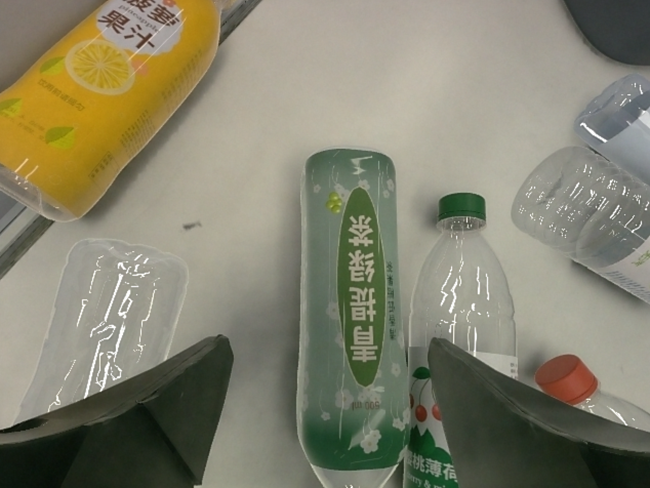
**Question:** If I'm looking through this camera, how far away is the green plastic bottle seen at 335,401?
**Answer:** 0.194 m

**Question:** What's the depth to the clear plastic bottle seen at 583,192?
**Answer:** 0.243 m

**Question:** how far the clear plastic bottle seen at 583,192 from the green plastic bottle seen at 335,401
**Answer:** 0.201 m

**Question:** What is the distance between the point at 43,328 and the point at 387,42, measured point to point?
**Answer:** 0.333 m

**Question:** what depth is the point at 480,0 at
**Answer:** 0.362 m

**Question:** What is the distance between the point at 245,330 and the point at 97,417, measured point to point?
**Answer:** 0.176 m

